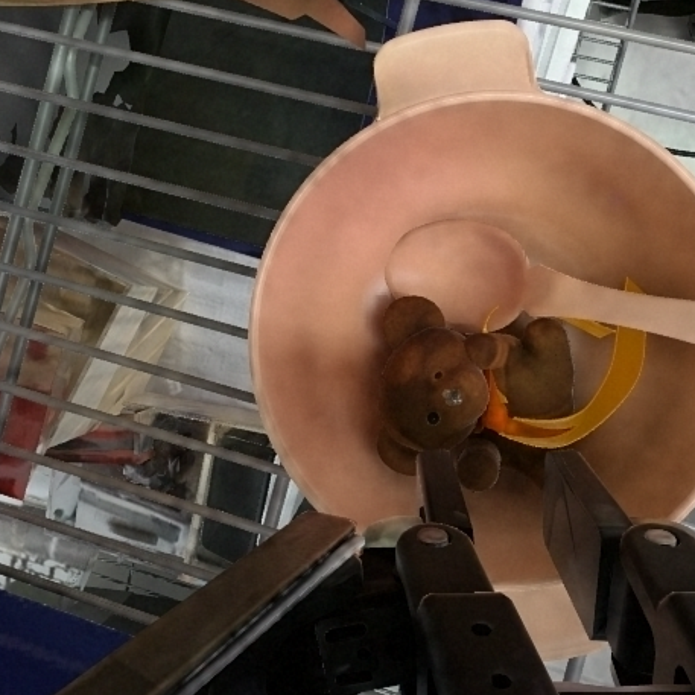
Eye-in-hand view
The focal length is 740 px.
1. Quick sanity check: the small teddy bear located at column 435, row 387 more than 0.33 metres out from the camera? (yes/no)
No.
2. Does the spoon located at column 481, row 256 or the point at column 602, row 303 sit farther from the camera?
I think the spoon located at column 481, row 256.
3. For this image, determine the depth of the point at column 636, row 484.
It's 0.199 metres away.
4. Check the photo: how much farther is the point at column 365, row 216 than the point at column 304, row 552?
About 0.109 metres.
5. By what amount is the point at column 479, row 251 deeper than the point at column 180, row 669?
It's 0.137 metres farther away.
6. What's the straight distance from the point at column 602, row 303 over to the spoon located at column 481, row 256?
Approximately 0.045 metres.
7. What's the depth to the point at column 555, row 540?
About 0.157 metres.
